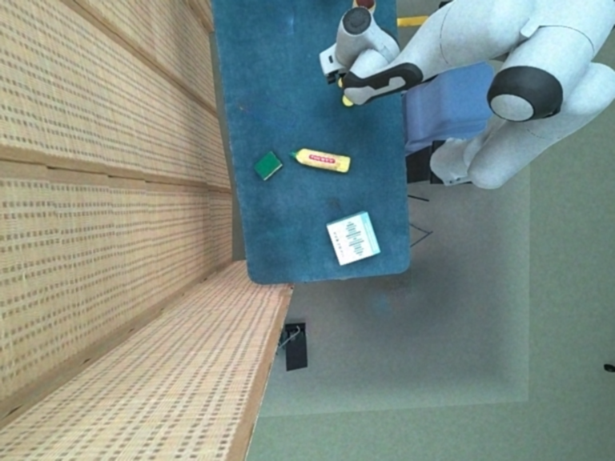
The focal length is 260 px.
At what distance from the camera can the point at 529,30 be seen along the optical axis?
1.344 feet

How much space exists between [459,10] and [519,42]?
114mm

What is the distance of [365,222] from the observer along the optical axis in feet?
3.32

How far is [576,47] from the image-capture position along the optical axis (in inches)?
15.09

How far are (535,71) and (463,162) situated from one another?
1.608 ft

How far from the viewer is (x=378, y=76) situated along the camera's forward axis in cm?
61.0

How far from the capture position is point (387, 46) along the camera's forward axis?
26.27 inches

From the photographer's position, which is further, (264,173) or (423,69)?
(264,173)

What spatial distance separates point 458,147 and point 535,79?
51.7 centimetres

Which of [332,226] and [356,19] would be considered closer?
[356,19]

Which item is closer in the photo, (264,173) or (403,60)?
(403,60)

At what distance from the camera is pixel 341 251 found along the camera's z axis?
1030 mm

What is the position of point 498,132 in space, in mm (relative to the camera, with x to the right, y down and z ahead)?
(471, -242, 644)

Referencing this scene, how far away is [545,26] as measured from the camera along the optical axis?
1.316 feet

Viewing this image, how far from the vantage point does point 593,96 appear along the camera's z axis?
43.1 centimetres

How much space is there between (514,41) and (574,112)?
165mm

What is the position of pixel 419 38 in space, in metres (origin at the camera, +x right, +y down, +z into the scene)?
(0.223, -0.384, 0.520)
